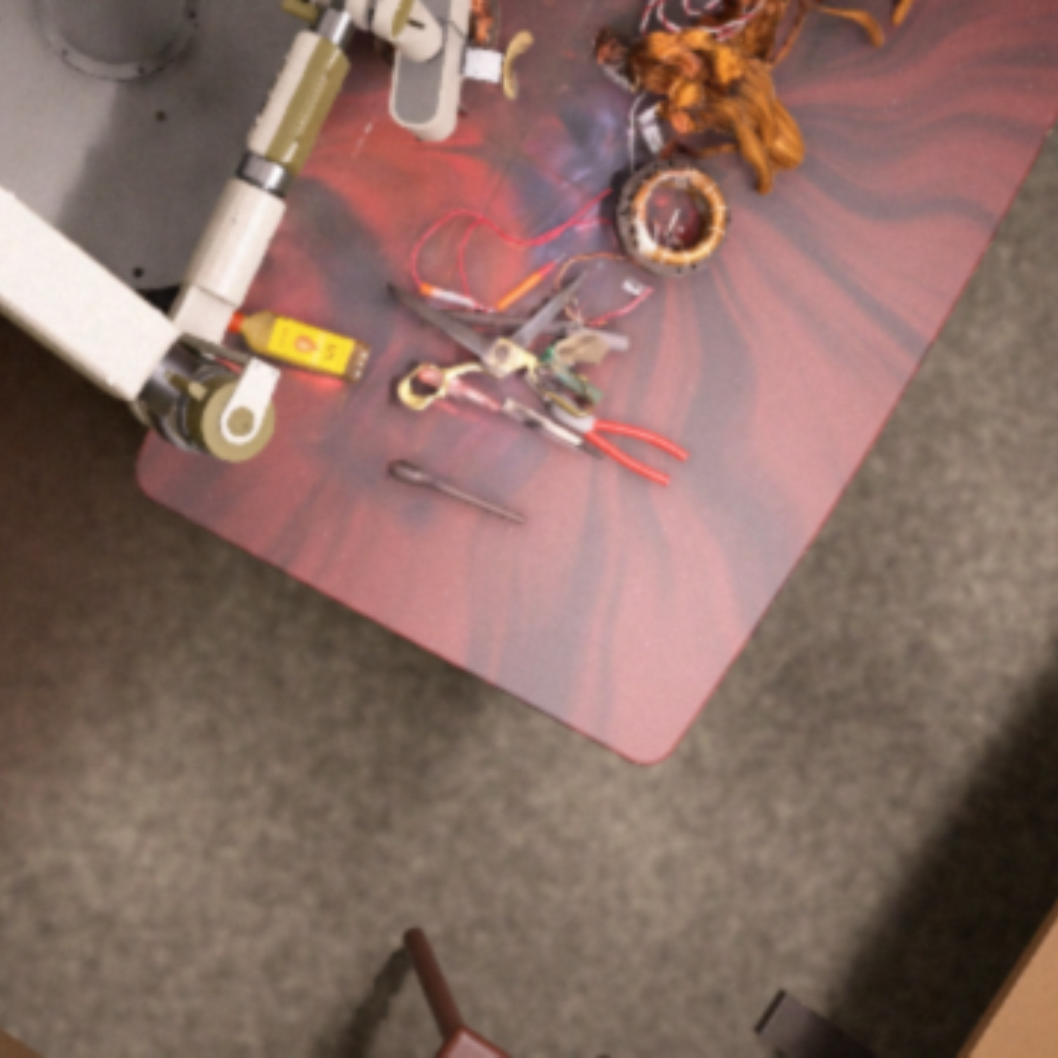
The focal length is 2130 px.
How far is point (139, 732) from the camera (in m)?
2.841
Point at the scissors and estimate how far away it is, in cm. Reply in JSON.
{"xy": [496, 355], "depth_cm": 216.4}
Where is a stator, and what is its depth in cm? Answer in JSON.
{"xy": [694, 257], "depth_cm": 216.6}
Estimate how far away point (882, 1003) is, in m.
3.009
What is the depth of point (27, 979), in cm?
281.6
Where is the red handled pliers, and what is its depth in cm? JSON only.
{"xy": [590, 425], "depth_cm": 219.8}
